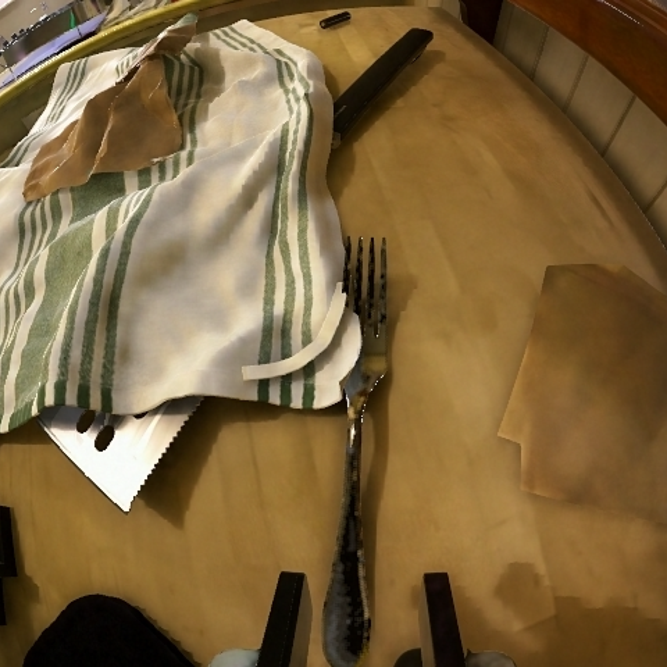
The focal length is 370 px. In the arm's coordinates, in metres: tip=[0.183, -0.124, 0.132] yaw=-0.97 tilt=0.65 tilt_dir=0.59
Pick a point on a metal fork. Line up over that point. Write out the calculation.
Metal fork: at (350, 587)
Going straight down, the gripper lands at: (365, 555)
Gap right in the image ~ -0.007 m
Gap up in the image ~ -0.014 m
Image right, in the arm's axes = (cos(yaw), sin(yaw)) = (cos(-0.97), sin(-0.97)) = (0.565, -0.825)
Image up, in the arm's axes = (-sin(yaw), cos(yaw)) = (0.825, 0.565)
Move = gap right * image right + gap up * image up = -0.007 * (0.565, -0.825) + (-0.014) * (0.825, 0.565) = (-0.016, -0.002) m
Goal = tip + move = (0.183, -0.124) + (-0.016, -0.002) = (0.167, -0.126) m
Distance to move = sqrt((-0.016)**2 + (-0.002)**2) = 0.016 m
Lined up to begin with (within 0.02 m)? 0.016 < 0.02, so yes
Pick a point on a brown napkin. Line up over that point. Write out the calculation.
Brown napkin: at (603, 345)
Going straight down, the gripper lands at: (365, 555)
Gap right in the image ~ 0.134 m
Gap up in the image ~ 0.101 m
Image right, in the arm's axes = (cos(yaw), sin(yaw)) = (cos(-0.97), sin(-0.97)) = (0.565, -0.825)
Image up, in the arm's axes = (-sin(yaw), cos(yaw)) = (0.825, 0.565)
Move = gap right * image right + gap up * image up = 0.134 * (0.565, -0.825) + 0.101 * (0.825, 0.565) = (0.159, -0.053) m
Goal = tip + move = (0.183, -0.124) + (0.159, -0.053) = (0.342, -0.177) m
Distance to move = sqrt(0.159**2 + (-0.053)**2) = 0.168 m
Lined up to begin with (within 0.02 m)? 0.168 >= 0.02, so no
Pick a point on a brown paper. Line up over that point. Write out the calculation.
Brown paper: at (111, 127)
Going straight down, the gripper lands at: (365, 555)
Gap right in the image ~ -0.214 m
Gap up in the image ~ 0.277 m
Image right, in the arm's axes = (cos(yaw), sin(yaw)) = (cos(-0.97), sin(-0.97)) = (0.565, -0.825)
Image up, in the arm's axes = (-sin(yaw), cos(yaw)) = (0.825, 0.565)
Move = gap right * image right + gap up * image up = -0.214 * (0.565, -0.825) + 0.277 * (0.825, 0.565) = (0.108, 0.333) m
Goal = tip + move = (0.183, -0.124) + (0.108, 0.333) = (0.291, 0.209) m
Distance to move = sqrt(0.108**2 + 0.333**2) = 0.350 m
Lined up to begin with (within 0.02 m)? 0.350 >= 0.02, so no
